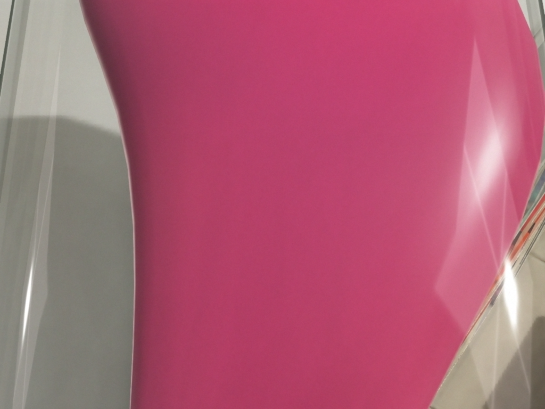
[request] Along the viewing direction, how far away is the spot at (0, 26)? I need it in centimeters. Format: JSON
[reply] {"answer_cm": 23.5}
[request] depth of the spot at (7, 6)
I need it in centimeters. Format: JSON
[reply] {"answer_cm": 24.1}
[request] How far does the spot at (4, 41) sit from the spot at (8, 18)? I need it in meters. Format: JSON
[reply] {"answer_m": 0.013}
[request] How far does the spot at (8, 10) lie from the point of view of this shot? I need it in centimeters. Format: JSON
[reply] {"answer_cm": 24.0}
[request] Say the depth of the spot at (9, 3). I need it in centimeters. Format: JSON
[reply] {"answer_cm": 24.2}
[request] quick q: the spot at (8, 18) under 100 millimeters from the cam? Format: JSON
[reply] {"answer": false}
